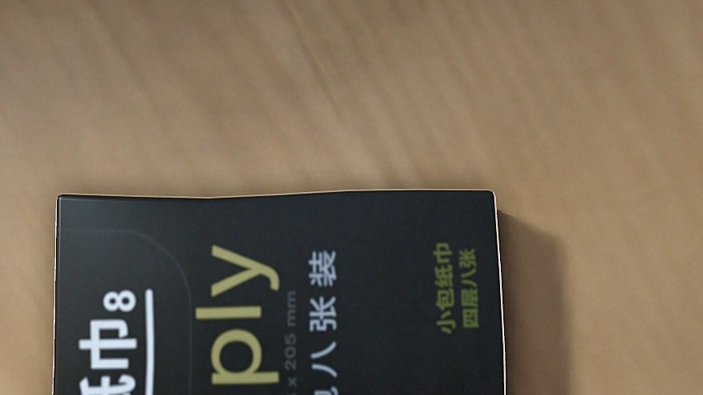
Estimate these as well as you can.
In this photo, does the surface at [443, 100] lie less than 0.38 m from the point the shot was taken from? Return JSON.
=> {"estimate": true}
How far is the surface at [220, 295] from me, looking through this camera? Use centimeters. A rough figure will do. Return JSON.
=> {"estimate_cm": 14}
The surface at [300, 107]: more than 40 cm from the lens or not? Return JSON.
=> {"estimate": false}
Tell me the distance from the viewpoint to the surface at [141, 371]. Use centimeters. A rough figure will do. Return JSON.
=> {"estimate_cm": 14}
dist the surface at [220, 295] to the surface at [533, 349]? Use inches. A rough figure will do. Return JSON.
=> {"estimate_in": 2}
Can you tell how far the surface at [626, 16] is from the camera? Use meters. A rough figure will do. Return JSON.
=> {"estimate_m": 0.16}
